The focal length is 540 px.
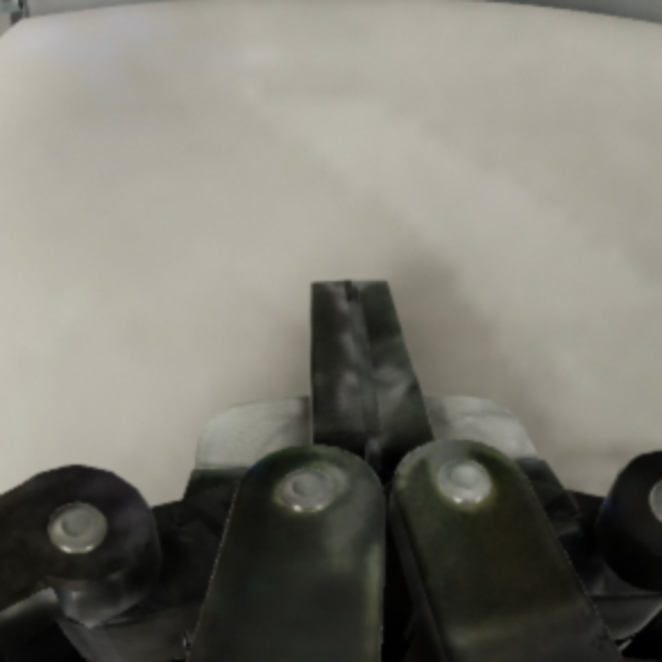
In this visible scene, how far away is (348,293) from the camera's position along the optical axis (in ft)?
0.254

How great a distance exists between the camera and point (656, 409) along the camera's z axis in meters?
0.089

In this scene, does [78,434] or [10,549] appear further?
[78,434]

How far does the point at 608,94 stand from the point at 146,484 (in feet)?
0.592

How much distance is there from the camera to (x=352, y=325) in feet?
0.229

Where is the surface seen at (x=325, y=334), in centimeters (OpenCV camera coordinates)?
(-0.1, 0.0, 6.9)

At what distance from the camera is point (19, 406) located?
88 mm

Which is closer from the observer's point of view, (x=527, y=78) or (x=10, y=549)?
(x=10, y=549)

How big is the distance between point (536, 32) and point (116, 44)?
0.172 metres

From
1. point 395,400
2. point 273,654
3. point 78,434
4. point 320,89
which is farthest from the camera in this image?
point 320,89

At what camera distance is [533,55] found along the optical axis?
6.85 inches

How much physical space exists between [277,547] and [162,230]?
3.67 inches

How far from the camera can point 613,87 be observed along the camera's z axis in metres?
0.162

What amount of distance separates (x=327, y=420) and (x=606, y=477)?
0.057m

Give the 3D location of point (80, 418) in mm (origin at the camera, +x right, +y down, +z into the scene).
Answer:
(-43, 17, 88)

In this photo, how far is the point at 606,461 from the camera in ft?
0.275

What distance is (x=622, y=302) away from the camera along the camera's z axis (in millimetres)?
104

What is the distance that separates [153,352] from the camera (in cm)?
9.7

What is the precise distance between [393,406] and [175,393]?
49 mm

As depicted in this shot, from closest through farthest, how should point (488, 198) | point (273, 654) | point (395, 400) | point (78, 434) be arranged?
1. point (273, 654)
2. point (395, 400)
3. point (78, 434)
4. point (488, 198)

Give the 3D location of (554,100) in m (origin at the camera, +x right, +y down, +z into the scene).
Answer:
(0.073, -0.071, 0.153)

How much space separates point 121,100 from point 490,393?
0.139 meters

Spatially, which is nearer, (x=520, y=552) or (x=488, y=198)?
(x=520, y=552)
